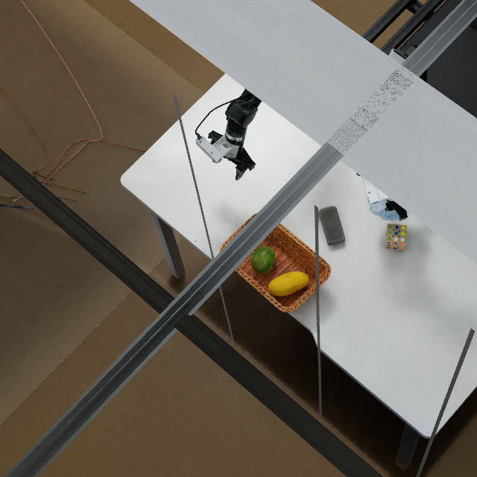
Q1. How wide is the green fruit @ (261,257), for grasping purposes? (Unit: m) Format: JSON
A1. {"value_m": 0.06}

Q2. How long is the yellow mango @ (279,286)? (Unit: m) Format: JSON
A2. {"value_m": 0.11}

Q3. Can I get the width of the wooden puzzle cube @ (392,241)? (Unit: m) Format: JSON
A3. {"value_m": 0.06}

